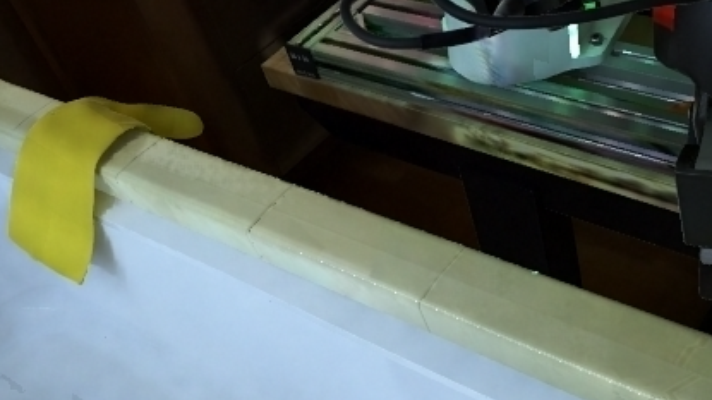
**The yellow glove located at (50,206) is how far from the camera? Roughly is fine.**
Approximately 78 centimeters

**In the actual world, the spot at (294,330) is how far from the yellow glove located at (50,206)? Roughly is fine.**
Approximately 27 centimeters

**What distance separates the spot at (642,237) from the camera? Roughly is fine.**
Approximately 82 centimeters

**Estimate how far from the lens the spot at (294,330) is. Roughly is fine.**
Approximately 64 centimeters

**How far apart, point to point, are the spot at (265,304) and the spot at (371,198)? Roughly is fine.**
Approximately 147 centimeters

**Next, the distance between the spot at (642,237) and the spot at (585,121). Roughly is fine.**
Approximately 14 centimeters

